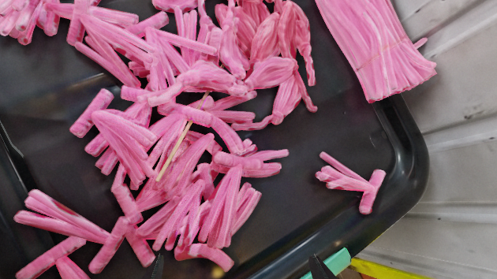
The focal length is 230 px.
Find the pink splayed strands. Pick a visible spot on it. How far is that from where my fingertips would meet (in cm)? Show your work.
Where the fingertips would meet: pixel (234, 250), depth ≈ 12.4 cm
Pink splayed strands: pixel (64, 224), depth ≈ 19.6 cm
Ahead = object depth - fingertip depth = 19.6 - 12.4 = 7.2 cm
Right of the fingertips ≈ -14.1 cm
Down from the fingertips ≈ 0.5 cm
Distance = √(ahead² + right² + down²) = √(7.2² + (-14.1)² + 0.5²) = 15.8 cm
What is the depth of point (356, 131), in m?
0.295
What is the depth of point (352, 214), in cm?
28.4
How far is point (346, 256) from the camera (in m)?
0.257
